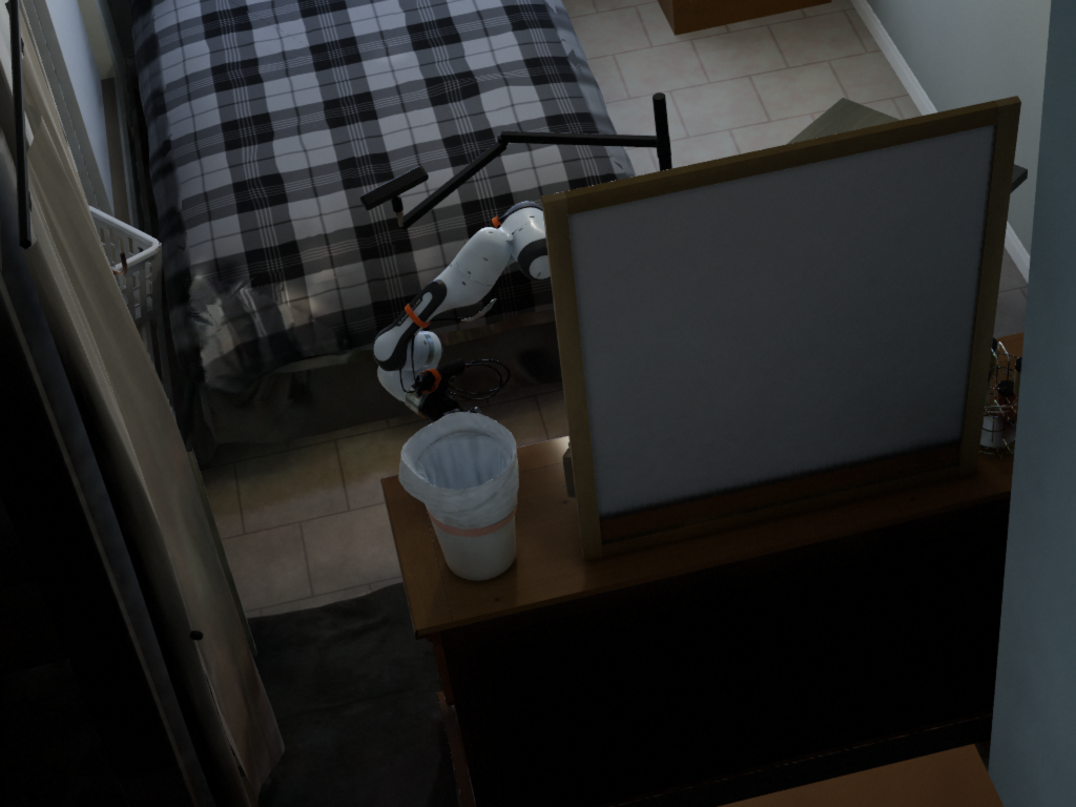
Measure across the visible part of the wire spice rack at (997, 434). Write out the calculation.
Physical size ≈ 23.2 cm
Edges: (996, 453), (1006, 351)
Size in pixels = √((1006 - 996)² + (453 - 351)²) = 102 px
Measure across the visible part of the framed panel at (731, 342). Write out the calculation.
Physical size ≈ 90.6 cm
Edges: (562, 378), (999, 286)
Size in pixels = √((999 - 562)² + (378 - 286)²) = 447 px
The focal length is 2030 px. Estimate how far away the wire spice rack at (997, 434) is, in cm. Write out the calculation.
Distance from the camera = focal length × physical size / size in pixels = 2030 × 23.2 / 102 = 461.7 cm
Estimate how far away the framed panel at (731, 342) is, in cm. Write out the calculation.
Distance from the camera = focal length × physical size / size in pixels = 2030 × 90.6 / 447 = 411.4 cm
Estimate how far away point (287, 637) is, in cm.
555.0
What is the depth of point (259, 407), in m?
5.953
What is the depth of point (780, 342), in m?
4.091
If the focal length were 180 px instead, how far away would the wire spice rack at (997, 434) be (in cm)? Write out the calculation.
Distance from the camera = focal length × physical size / size in pixels = 180 × 23.2 / 102 = 40.9 cm
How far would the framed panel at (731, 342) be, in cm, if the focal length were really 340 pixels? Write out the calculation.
Distance from the camera = focal length × physical size / size in pixels = 340 × 90.6 / 447 = 68.9 cm
